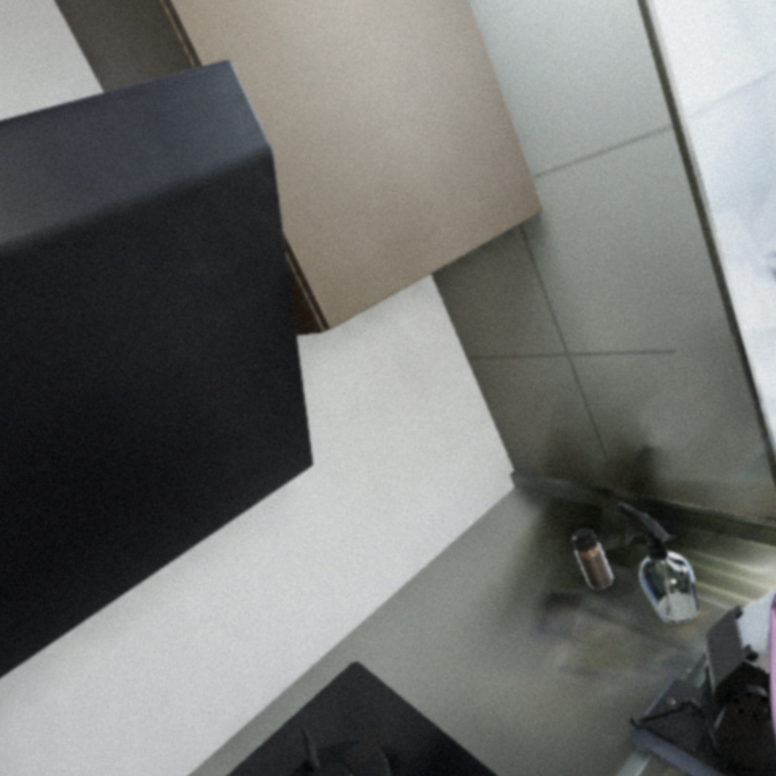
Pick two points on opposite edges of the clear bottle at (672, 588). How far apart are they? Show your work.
True size ~ 6.5 cm
Edges: (646, 594), (694, 583)
Apparent size = sqrt((694 - 646)**2 + (594 - 583)**2) = 49 px
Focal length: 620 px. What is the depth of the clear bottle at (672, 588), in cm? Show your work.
Depth = focal length * true size / apparent size = 620 * 6.5 / 49 = 82.2 cm
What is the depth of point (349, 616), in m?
1.15
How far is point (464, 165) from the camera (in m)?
0.84
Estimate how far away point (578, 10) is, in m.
0.75
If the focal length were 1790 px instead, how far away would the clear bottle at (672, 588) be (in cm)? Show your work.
Depth = focal length * true size / apparent size = 1790 * 6.5 / 49 = 237.4 cm
